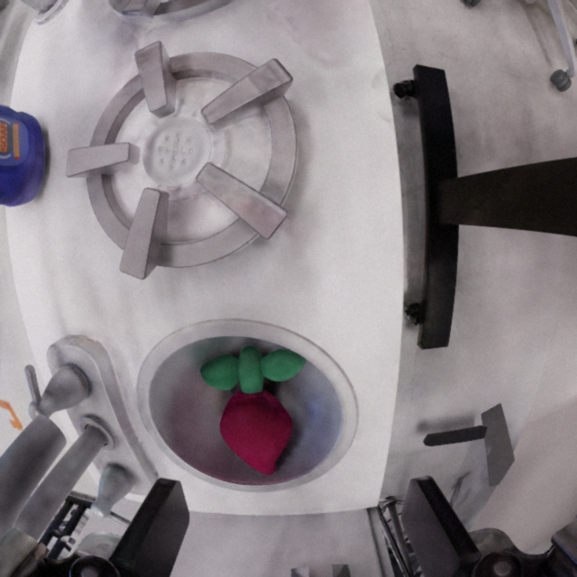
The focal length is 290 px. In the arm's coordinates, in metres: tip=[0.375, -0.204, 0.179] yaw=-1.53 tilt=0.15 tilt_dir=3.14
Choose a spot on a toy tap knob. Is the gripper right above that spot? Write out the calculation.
Toy tap knob: pixel (111, 475)
Where the gripper would land: (292, 344)
Offset right in the image ≈ -0.148 m
Offset up in the image ≈ -0.103 m
Image right, in the arm's axes = (cos(yaw), sin(yaw)) = (cos(-1.53), sin(-1.53)) = (0.041, -0.999)
Image up, in the arm's axes = (-sin(yaw), cos(yaw)) = (0.999, 0.041)
Move = offset right × image right + offset up × image up = -0.148 × (0.041, -0.999) + (-0.103) × (0.999, 0.041) = (-0.109, 0.144) m
Target = tip + move = (0.375, -0.204) + (-0.109, 0.144) = (0.266, -0.060) m
Length of the move = √((-0.109)² + 0.144²) = 0.181 m
Lined up (within 0.02 m)? 0.181 ≥ 0.02, so no
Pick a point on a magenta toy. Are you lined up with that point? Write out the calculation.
Magenta toy: pixel (270, 423)
Where the gripper would land: (292, 344)
Offset right in the image ≈ -0.016 m
Offset up in the image ≈ -0.058 m
Image right, in the arm's axes = (cos(yaw), sin(yaw)) = (cos(-1.53), sin(-1.53)) = (0.041, -0.999)
Image up, in the arm's axes = (-sin(yaw), cos(yaw)) = (0.999, 0.041)
Move = offset right × image right + offset up × image up = -0.016 × (0.041, -0.999) + (-0.058) × (0.999, 0.041) = (-0.059, 0.014) m
Target = tip + move = (0.375, -0.204) + (-0.059, 0.014) = (0.316, -0.190) m
Length of the move = √((-0.059)² + 0.014²) = 0.061 m
Lined up (within 0.02 m)? 0.061 ≥ 0.02, so no
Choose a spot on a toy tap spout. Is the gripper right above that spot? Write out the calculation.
Toy tap spout: pixel (61, 480)
Where the gripper would land: (292, 344)
Offset right in the image ≈ -0.148 m
Offset up in the image ≈ -0.060 m
Image right, in the arm's axes = (cos(yaw), sin(yaw)) = (cos(-1.53), sin(-1.53)) = (0.041, -0.999)
Image up, in the arm's axes = (-sin(yaw), cos(yaw)) = (0.999, 0.041)
Move = offset right × image right + offset up × image up = -0.148 × (0.041, -0.999) + (-0.060) × (0.999, 0.041) = (-0.066, 0.145) m
Target = tip + move = (0.375, -0.204) + (-0.066, 0.145) = (0.309, -0.059) m
Length of the move = √((-0.066)² + 0.145²) = 0.159 m
Lined up (within 0.02 m)? 0.159 ≥ 0.02, so no
